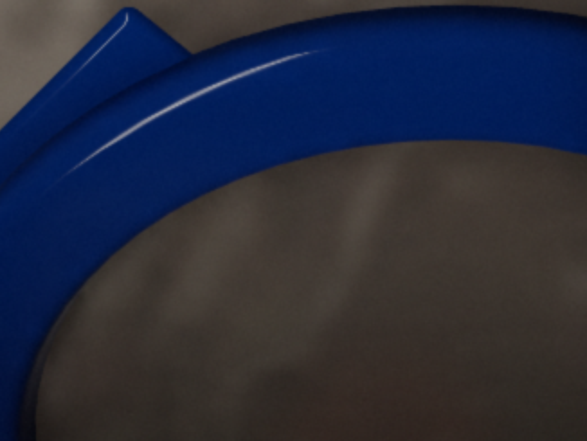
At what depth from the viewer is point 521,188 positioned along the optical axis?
0.303 ft

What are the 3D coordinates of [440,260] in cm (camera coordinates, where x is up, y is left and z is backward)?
(-0.3, -1.1, -9.7)

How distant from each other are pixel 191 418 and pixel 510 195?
3.2cm

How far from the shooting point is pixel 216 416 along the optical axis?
0.107 meters

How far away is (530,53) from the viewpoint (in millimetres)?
83

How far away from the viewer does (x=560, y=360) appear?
10.2 cm

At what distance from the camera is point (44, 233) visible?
9.3cm

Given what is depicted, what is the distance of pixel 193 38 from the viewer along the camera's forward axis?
0.087 metres

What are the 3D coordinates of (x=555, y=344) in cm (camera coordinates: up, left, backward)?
(-0.9, -2.0, -10.1)

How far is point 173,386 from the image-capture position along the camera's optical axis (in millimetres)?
105

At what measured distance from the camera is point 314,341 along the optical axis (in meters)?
0.102

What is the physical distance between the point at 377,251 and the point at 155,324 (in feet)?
0.059

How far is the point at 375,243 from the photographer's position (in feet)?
0.315

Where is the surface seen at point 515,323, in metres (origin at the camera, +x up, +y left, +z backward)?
(-0.008, -0.017, -0.100)

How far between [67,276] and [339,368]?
0.073 ft

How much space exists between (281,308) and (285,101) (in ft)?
0.066
